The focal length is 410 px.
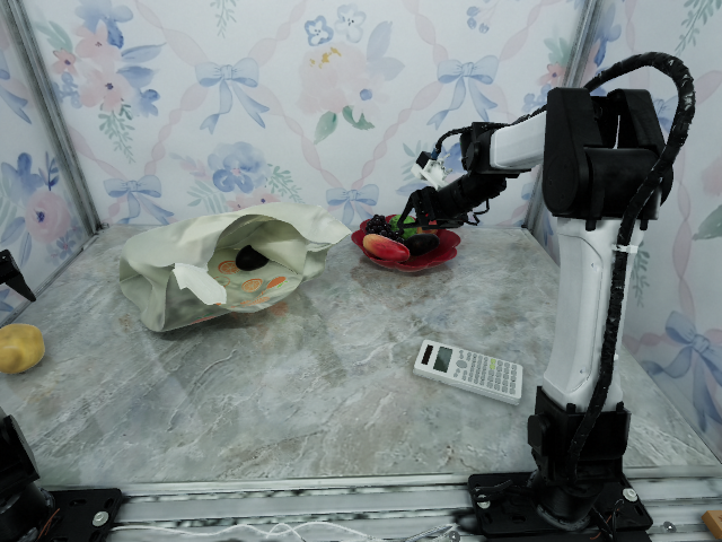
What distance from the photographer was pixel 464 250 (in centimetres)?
101.3

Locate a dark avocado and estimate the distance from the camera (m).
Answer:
[243,260], 0.868 m

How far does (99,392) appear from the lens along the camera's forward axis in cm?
61.3

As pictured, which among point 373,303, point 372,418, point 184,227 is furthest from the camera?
point 373,303

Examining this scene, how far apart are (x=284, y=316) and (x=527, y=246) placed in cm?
65.1

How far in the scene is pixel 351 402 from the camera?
2.005 feet

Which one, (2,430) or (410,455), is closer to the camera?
(2,430)

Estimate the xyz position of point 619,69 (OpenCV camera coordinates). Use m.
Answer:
(0.236, -0.183, 0.370)

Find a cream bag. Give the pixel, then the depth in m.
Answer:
(200, 286), 0.541 m

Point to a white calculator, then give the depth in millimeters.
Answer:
[451,370], 649 millimeters

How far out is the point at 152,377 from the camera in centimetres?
64.0

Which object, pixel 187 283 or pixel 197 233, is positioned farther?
pixel 197 233

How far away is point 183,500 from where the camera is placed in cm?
48.5

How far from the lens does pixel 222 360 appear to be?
2.214 ft

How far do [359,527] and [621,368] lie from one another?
51.3cm

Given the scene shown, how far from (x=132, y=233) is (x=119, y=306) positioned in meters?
0.321

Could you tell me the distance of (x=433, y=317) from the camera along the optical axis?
78.5 cm

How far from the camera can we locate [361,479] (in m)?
0.513

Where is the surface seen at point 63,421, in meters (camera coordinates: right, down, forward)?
(-0.417, 0.211, 0.568)

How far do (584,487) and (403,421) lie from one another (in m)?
0.235
